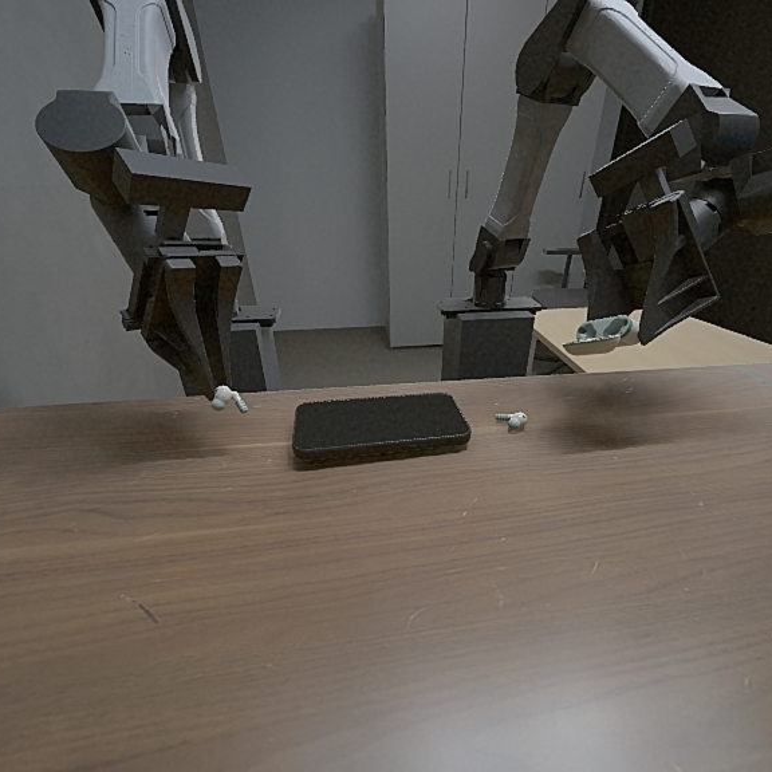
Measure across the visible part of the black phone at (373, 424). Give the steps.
Real span ≈ 16.9 cm
Opposite edges: (293, 432), (463, 416)
Span in the image = sqrt((463 - 293)^2 + (432 - 416)^2) = 171 px
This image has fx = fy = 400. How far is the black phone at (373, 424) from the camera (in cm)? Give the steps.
Depth = focal length * real span / span in the image = 400 * 16.9 / 171 = 39.5 cm
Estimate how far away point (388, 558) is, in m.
0.285
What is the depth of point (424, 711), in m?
0.205
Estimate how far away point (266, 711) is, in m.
0.205
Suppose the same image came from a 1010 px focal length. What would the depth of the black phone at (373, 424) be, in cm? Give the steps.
Depth = focal length * real span / span in the image = 1010 * 16.9 / 171 = 99.8 cm
